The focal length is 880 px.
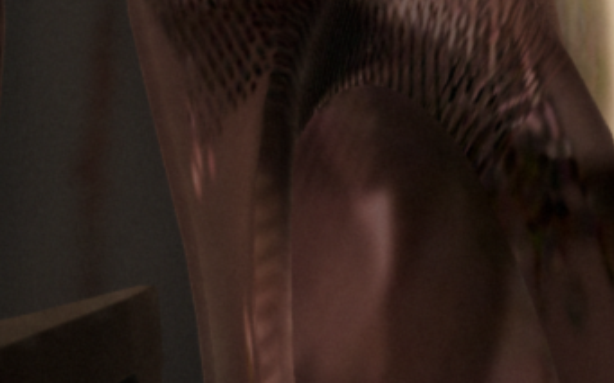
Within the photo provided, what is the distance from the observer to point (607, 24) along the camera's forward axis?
0.21 metres

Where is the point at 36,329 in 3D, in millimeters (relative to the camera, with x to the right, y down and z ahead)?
(-25, 13, 84)

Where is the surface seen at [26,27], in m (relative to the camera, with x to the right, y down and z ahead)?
(-0.071, -0.041, 0.223)

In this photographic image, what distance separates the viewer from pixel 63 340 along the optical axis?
8.8 centimetres

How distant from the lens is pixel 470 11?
0.17 meters

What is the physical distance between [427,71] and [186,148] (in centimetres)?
5.8

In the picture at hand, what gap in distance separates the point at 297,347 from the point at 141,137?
67 millimetres

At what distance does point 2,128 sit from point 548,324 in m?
0.13

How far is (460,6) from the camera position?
172 mm

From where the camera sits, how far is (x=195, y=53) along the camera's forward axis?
0.17m

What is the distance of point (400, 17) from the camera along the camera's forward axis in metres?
0.19

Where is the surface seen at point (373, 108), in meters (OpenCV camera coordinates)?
(0.016, -0.020, 0.210)

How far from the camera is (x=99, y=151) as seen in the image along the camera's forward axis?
0.696 ft

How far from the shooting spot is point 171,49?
0.18m

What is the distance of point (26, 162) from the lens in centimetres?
20.9
